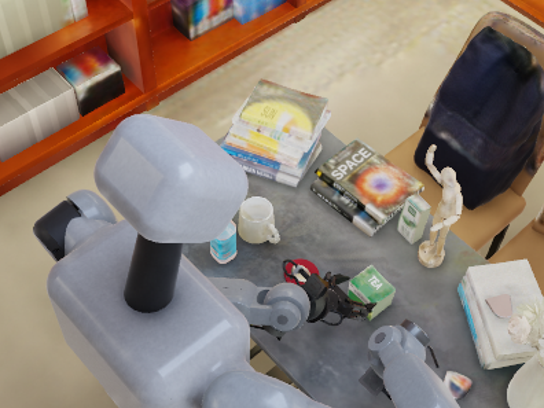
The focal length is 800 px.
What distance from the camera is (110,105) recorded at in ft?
10.50

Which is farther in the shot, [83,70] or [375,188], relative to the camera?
[83,70]

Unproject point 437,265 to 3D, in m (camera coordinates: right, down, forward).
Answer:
(0.410, 0.153, 1.990)

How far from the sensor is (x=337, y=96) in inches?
134.08

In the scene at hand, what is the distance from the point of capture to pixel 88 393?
101.12 inches

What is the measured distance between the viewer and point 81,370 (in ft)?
8.59

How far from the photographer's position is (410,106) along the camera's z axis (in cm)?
338.1

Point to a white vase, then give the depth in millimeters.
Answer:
[533, 400], 1687 millimeters

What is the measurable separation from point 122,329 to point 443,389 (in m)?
0.49

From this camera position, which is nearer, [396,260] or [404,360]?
[404,360]

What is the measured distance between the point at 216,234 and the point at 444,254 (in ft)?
3.66

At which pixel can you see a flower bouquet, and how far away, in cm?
(537, 322), 160.8 cm

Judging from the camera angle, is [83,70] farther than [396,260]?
Yes

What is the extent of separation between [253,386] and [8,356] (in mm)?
1756

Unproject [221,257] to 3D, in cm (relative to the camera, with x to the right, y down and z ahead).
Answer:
(-12.2, 13.0, 195.7)

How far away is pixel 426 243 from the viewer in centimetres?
201.2

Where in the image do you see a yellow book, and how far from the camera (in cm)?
[275, 114], 214.5 cm

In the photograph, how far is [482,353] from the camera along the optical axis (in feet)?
5.94

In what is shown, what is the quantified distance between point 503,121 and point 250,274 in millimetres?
891

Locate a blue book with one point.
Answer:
(235,151)

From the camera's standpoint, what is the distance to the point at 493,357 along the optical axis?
5.857ft
